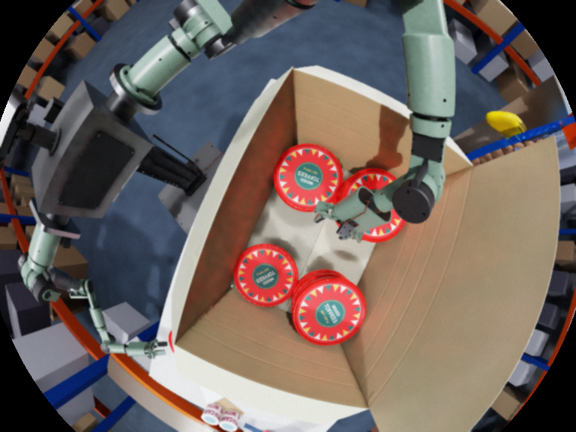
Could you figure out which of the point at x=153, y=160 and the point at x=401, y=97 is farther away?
The point at x=401, y=97

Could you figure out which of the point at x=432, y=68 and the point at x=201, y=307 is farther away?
The point at x=201, y=307

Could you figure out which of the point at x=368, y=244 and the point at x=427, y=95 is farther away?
The point at x=368, y=244

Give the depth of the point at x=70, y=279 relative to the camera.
0.468 meters

